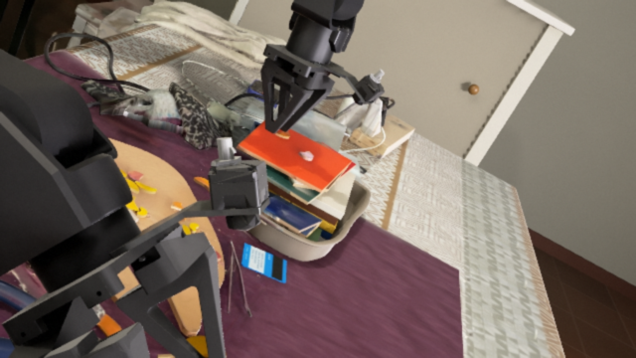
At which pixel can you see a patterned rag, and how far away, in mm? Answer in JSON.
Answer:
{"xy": [171, 103], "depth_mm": 995}

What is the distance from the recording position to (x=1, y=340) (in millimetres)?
521

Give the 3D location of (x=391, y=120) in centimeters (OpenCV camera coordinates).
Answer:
(15.4, -12.3, 152.1)

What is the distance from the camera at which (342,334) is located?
769mm

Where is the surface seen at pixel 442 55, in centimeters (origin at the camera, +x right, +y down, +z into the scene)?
(38.2, -37.8, 220.7)

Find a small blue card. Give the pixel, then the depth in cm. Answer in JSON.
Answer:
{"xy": [257, 256], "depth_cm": 82.0}

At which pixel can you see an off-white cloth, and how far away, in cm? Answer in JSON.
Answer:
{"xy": [216, 34], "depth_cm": 144.2}

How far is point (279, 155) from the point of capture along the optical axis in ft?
3.045

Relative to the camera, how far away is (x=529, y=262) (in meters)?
1.252

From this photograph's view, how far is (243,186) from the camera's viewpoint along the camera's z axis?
35.4cm

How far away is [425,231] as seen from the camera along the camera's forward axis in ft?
3.756

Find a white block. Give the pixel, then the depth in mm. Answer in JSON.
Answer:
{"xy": [329, 198], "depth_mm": 925}

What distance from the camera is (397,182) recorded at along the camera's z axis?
4.212 ft

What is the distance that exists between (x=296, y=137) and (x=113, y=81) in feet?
0.908

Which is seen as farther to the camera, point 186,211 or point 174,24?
point 174,24

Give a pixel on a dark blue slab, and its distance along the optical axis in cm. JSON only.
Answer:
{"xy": [291, 215], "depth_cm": 86.3}

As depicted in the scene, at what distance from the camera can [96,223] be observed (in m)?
0.362

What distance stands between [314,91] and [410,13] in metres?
1.374

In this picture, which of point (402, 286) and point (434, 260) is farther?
point (434, 260)

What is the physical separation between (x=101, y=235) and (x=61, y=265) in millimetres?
24

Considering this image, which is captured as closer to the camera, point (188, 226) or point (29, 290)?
point (29, 290)

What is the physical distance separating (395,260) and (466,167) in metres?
0.650

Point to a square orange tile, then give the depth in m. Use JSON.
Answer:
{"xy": [275, 148], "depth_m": 0.943}
